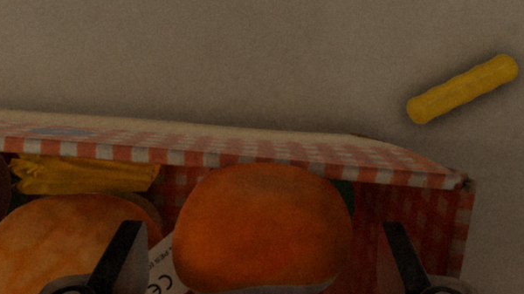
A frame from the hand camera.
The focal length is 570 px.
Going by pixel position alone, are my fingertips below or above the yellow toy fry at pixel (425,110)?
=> Below
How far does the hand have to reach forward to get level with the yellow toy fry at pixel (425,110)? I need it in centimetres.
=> 8.8 centimetres
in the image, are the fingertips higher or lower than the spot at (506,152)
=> Lower
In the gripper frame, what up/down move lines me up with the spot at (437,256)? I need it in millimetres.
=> 10 millimetres down
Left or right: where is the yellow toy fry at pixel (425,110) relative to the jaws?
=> Right
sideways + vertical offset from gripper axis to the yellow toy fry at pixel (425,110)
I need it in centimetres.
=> 7.4 centimetres to the right, 1.7 centimetres up
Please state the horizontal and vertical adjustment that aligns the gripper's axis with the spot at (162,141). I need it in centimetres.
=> 3.2 centimetres to the left, 2.8 centimetres up
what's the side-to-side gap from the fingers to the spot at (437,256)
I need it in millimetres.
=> 59 millimetres to the right
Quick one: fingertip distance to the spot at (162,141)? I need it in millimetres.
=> 45 millimetres
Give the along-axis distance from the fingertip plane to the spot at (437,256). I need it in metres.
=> 0.006 metres
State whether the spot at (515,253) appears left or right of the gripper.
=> Right
